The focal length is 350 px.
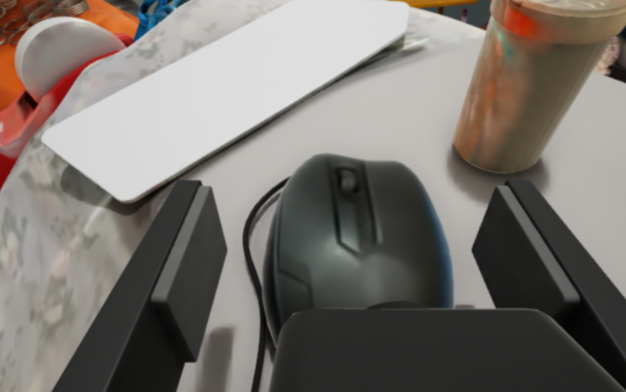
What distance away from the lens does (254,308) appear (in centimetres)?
14.1

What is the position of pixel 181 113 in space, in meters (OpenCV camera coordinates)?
(-0.077, -0.049, 0.211)

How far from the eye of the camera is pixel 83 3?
18.03 inches

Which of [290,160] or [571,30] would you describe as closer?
[571,30]

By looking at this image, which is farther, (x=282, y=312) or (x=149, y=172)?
(x=149, y=172)

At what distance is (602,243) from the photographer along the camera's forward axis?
0.141 metres

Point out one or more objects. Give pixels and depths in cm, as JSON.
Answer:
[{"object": "black cable", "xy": [257, 371], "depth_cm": 12.4}, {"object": "flat white panel", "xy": [178, 102], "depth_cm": 21.6}]

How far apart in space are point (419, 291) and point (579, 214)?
97 mm

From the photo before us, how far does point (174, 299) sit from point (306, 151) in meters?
0.124

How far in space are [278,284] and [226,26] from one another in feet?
0.716

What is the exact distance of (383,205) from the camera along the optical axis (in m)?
0.121

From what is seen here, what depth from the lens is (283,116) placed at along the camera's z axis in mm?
210

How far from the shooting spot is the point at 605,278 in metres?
0.070

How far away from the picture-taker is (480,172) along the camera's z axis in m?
0.166

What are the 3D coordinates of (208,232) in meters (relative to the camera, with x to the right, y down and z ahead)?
(-0.028, 0.010, 0.096)

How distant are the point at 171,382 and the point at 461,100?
0.636 ft

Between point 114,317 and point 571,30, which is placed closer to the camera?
point 114,317

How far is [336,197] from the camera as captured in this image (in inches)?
4.94
